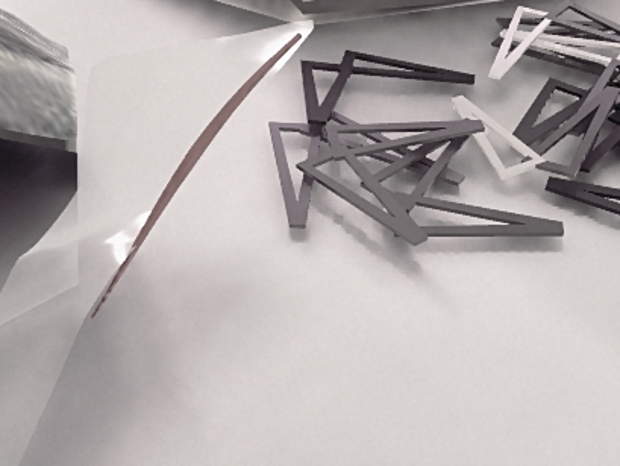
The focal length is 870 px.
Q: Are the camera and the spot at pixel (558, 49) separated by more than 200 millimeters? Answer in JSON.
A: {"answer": false}
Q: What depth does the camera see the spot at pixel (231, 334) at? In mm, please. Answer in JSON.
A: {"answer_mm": 93}
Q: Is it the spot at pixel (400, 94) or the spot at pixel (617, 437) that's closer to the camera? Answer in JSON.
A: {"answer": "spot at pixel (617, 437)"}
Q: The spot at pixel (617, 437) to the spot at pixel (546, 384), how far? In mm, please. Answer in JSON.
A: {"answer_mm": 9}
